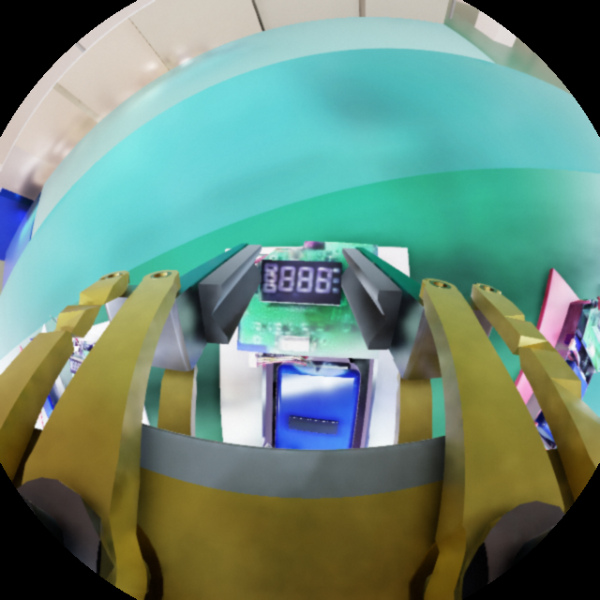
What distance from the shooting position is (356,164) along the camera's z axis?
0.237m

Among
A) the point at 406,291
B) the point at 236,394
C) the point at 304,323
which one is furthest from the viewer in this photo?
the point at 236,394

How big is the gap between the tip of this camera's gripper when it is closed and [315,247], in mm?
17

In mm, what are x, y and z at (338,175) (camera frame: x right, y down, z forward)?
(44, -141, 239)

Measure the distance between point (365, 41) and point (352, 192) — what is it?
1177 mm

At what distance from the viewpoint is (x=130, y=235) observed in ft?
0.927

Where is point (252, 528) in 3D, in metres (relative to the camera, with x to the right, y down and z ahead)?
(-0.004, 0.017, 0.011)

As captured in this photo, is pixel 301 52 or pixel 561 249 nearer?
pixel 561 249

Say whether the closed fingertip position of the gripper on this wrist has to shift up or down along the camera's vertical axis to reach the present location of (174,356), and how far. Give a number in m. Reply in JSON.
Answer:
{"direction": "down", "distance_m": 0.036}

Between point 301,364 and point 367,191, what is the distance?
0.192 meters

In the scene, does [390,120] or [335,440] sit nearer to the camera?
[335,440]

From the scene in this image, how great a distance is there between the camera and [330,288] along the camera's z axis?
0.416ft

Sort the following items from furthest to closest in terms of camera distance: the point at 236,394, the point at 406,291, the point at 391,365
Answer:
the point at 236,394 → the point at 391,365 → the point at 406,291

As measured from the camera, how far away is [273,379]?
0.222 meters

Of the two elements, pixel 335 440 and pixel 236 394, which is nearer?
pixel 335 440

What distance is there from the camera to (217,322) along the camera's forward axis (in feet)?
0.226

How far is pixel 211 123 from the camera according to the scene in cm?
27.8

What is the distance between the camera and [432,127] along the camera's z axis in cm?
22.5

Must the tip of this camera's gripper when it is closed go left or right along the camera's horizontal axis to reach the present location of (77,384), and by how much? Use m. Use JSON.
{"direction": "left", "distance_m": 0.025}

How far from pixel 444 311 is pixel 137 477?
4.9 cm

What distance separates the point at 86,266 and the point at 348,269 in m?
0.452

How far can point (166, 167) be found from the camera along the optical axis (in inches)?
11.15

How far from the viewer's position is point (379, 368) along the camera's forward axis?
0.210 metres

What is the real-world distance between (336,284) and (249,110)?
327 millimetres

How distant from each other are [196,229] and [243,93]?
0.851 ft

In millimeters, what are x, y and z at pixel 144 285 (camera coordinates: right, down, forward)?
(-36, -3, 46)

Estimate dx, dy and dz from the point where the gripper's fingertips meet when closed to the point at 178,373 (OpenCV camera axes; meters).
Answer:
(-0.035, 0.042, -0.072)
